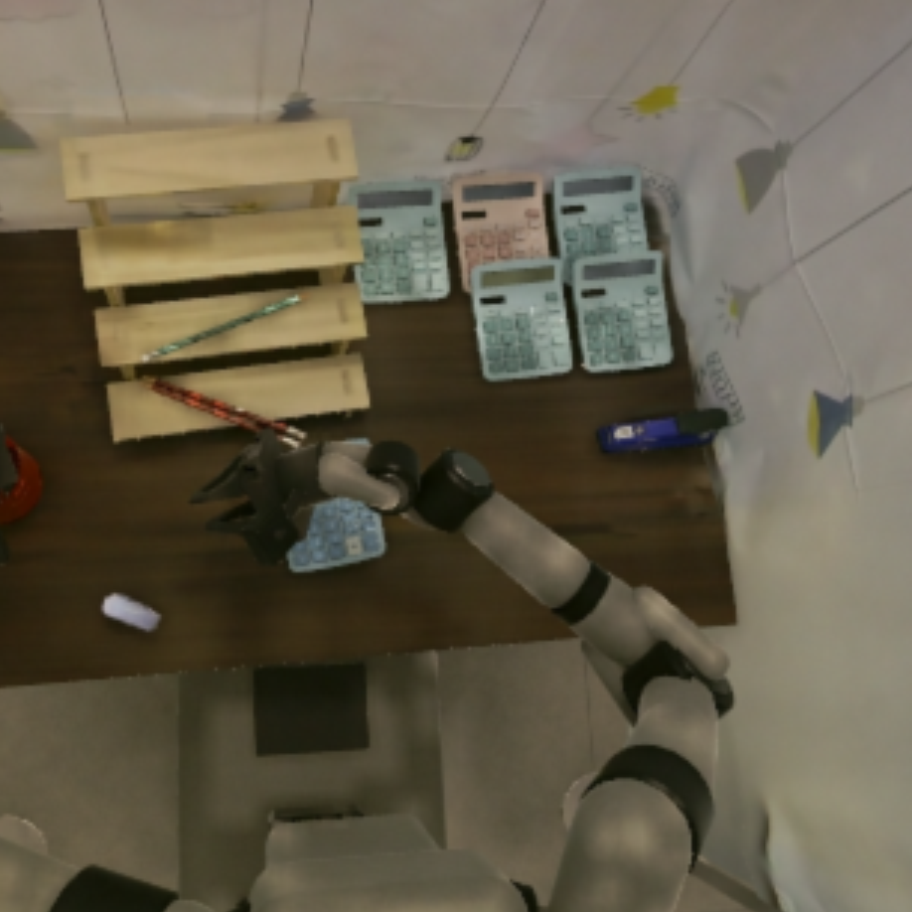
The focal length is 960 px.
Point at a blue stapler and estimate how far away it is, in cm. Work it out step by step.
Location: (672, 433)
Endpoints: (599, 446), (729, 422)
Size in pixels = √((729 − 599)² + (446 − 422)²) = 132 px
Physical size ≈ 16.6 cm
Depth = focal length × physical size / size in pixels = 960 × 16.6 / 132 = 120.7 cm
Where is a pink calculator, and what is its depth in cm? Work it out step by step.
Location: (499, 222)
Endpoints: (456, 236), (544, 227)
Size in pixels = √((544 − 456)² + (236 − 227)²) = 88 px
Physical size ≈ 12.2 cm
Depth = focal length × physical size / size in pixels = 960 × 12.2 / 88 = 133.1 cm
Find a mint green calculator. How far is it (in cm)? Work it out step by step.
Location: (624, 293)
Endpoints: (614, 253), (627, 369)
Size in pixels = √((627 − 614)² + (369 − 253)²) = 117 px
Physical size ≈ 15.5 cm
Depth = focal length × physical size / size in pixels = 960 × 15.5 / 117 = 127.2 cm
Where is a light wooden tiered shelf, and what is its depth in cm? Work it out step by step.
Location: (159, 156)
Endpoints: (97, 289), (345, 271)
Size in pixels = √((345 − 97)² + (289 − 271)²) = 249 px
Physical size ≈ 27.6 cm
Depth = focal length × physical size / size in pixels = 960 × 27.6 / 249 = 106.4 cm
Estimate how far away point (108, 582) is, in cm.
116.9
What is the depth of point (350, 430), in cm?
123.6
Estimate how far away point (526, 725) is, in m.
1.945
